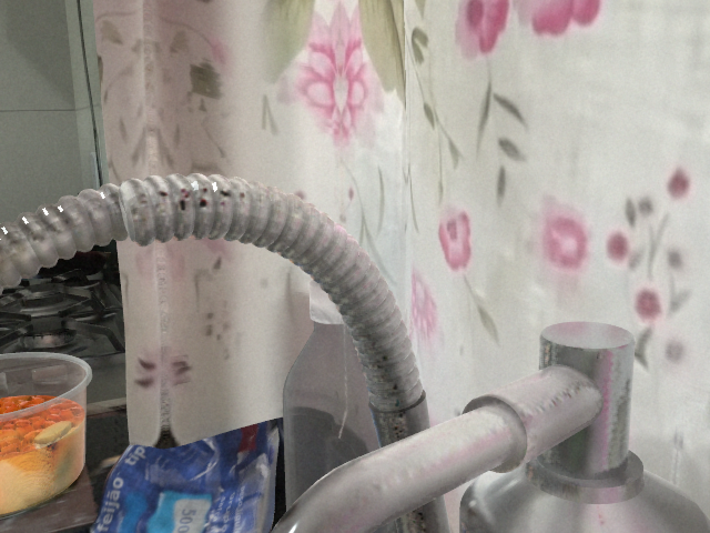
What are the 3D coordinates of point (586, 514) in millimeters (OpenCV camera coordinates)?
(56, 60, 174)

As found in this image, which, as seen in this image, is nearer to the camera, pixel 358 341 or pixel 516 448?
pixel 516 448

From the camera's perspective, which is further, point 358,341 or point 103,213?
point 358,341

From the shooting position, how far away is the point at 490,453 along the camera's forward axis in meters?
0.14

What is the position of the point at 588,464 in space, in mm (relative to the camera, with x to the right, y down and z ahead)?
(58, 49, 179)

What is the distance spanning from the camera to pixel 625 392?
0.18m

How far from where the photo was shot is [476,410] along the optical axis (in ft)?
0.49

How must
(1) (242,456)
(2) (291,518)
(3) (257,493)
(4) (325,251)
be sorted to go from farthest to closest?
(1) (242,456), (3) (257,493), (4) (325,251), (2) (291,518)

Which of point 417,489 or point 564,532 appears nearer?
point 417,489

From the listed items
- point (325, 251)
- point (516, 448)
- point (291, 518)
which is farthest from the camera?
point (325, 251)

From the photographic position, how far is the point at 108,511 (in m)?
0.55

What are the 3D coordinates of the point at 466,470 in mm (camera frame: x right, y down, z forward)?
(21, 38, 136)

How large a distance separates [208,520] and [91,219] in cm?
40.0

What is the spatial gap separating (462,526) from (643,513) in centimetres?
4.6

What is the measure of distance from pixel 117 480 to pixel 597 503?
18.43 inches

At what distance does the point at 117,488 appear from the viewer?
1.828 feet

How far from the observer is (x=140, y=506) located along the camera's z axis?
55.1 cm

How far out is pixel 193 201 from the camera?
185 millimetres

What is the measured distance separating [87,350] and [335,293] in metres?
0.81

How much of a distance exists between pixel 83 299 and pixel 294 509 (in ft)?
3.89

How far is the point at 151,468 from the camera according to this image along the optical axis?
0.57 meters

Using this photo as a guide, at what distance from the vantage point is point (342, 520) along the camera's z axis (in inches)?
4.46
